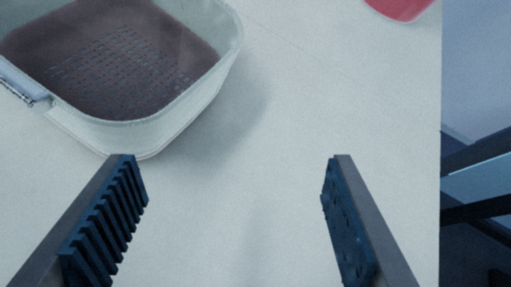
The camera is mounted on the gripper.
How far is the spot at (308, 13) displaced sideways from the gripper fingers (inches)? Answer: Right 3 in.
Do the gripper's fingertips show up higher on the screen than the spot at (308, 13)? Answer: No.
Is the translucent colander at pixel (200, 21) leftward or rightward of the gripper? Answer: Left.
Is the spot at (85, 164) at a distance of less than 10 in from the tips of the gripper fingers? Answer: Yes.
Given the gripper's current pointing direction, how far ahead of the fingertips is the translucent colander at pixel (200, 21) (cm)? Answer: About 19 cm.
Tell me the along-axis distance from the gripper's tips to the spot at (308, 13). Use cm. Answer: About 35 cm.
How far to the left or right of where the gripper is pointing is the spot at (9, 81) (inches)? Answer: Left 5 in.
